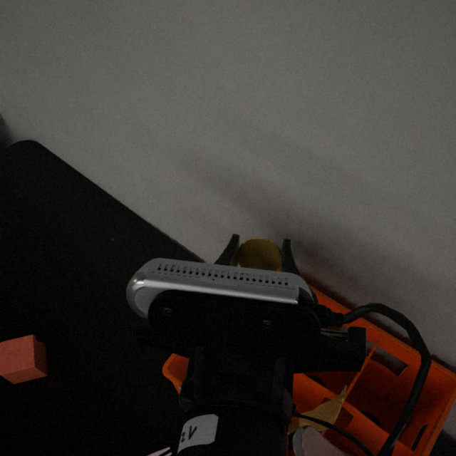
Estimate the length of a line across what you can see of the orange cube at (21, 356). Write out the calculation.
Real size ≈ 4.8 cm
Opposite edges: (17, 337), (27, 380)
Size in the image = √((27 - 17)² + (380 - 337)²) = 44 px
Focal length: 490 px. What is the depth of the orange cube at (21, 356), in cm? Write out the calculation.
Distance = focal length × real size / size in the image = 490 × 4.8 / 44 = 53.5 cm
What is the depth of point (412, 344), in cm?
40.3
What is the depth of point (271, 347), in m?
0.229
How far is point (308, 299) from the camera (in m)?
0.232
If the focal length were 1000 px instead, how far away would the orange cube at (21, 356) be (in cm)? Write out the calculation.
Distance = focal length × real size / size in the image = 1000 × 4.8 / 44 = 109.1 cm
